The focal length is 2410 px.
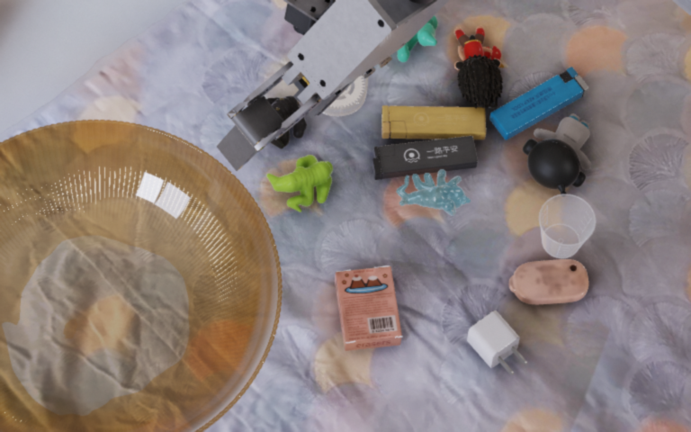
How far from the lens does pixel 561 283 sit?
5.907 ft

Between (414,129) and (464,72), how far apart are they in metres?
0.06

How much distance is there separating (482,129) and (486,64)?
51 millimetres

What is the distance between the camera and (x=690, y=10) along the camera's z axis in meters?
1.48

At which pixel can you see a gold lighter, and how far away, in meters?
[439,128], 1.852 meters

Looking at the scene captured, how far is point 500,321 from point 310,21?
0.941 feet

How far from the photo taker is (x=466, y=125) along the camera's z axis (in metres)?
1.85

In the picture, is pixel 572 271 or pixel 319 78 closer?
pixel 319 78

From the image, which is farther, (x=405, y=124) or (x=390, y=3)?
(x=405, y=124)

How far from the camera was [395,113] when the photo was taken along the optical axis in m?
1.86

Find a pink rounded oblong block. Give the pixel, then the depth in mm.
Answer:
(566, 288), 1799 mm

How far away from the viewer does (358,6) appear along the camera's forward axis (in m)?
1.54

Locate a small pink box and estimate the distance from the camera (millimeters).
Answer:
(380, 322), 1771 millimeters

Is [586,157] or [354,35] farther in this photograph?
[586,157]

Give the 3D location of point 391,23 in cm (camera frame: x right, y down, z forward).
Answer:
(3.0, -12.3, 153.7)

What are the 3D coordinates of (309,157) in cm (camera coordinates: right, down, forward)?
(-2.7, -4.4, 182.8)

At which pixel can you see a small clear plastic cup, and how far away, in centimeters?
[572,229], 183.1 centimeters

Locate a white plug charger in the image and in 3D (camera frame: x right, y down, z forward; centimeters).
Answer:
(499, 338), at (11.3, 9.0, 176.0)

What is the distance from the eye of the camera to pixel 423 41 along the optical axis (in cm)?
187.2

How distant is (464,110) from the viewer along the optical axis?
1860mm

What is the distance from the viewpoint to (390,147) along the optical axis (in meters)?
1.84

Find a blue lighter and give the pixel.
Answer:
[542, 108]

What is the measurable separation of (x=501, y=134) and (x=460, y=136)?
0.109 feet
